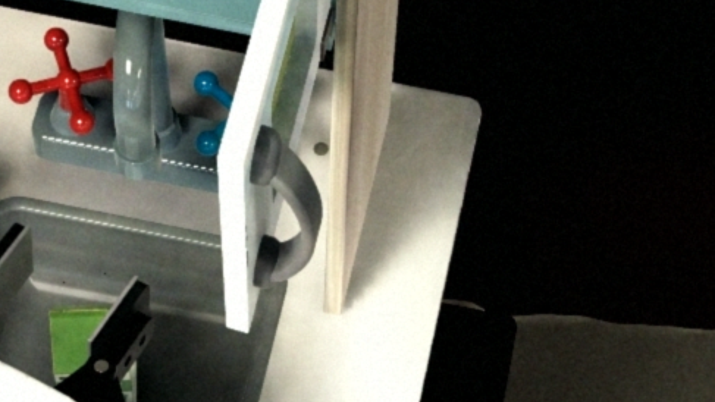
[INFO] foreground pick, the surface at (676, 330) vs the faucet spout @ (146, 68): The faucet spout @ (146, 68)
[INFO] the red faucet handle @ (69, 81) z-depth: 112.2 cm
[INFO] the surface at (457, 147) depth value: 118.3 cm
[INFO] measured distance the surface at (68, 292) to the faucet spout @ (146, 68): 22.0 cm
